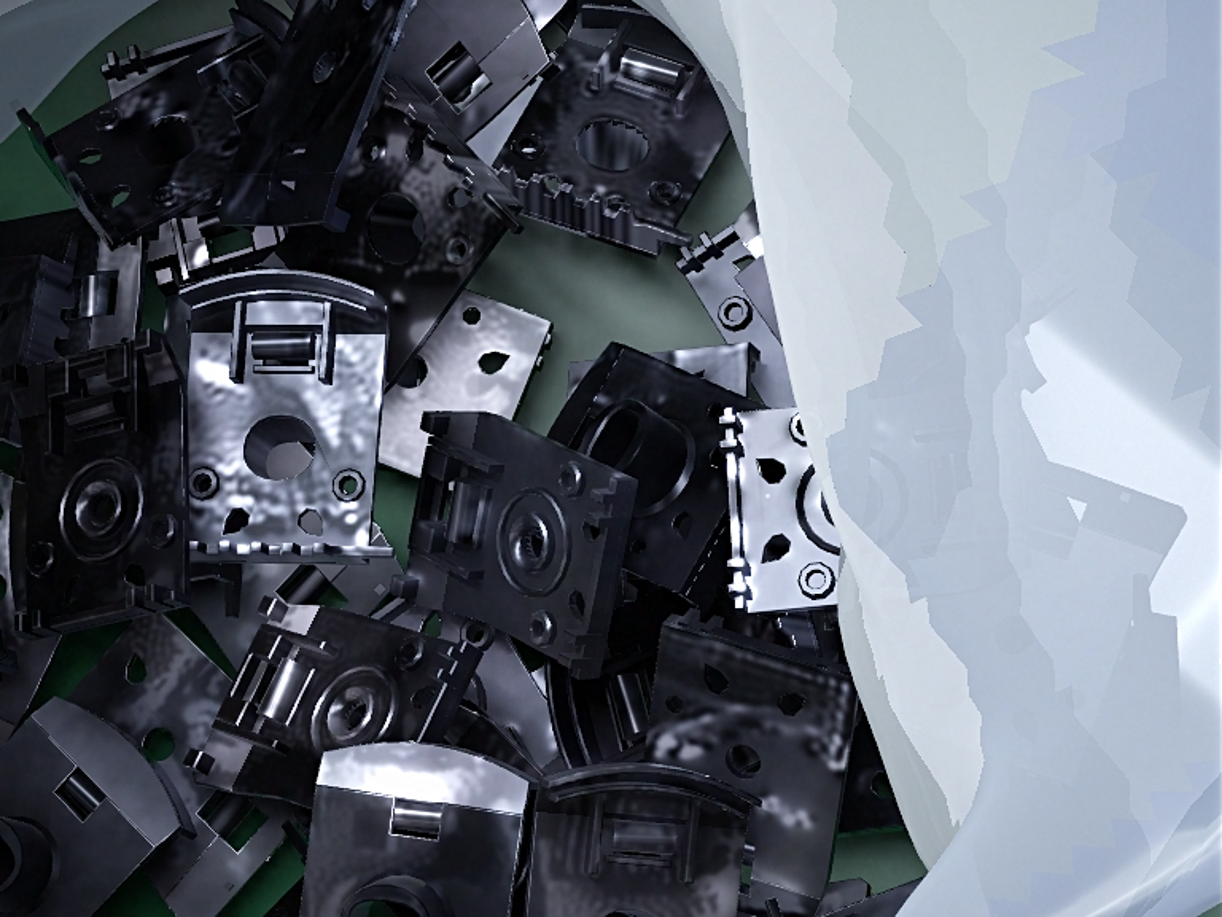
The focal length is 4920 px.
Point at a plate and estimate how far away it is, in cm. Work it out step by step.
Pixel: (156, 513)
Edges: (92, 348), (106, 623)
Size in the image = √((106 − 92)² + (623 − 348)²) = 275 px
True size ≈ 5.3 cm
Distance = focal length × true size / size in the image = 4920 × 5.3 / 275 = 94.8 cm
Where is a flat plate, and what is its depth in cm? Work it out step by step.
Pixel: (282, 757)
Edges: (307, 808), (357, 613)
Size in the image = √((357 − 307)² + (808 − 613)²) = 201 px
True size ≈ 3.9 cm
Distance = focal length × true size / size in the image = 4920 × 3.9 / 201 = 95.5 cm
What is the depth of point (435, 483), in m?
0.903
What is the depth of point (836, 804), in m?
0.856
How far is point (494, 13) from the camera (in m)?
0.927
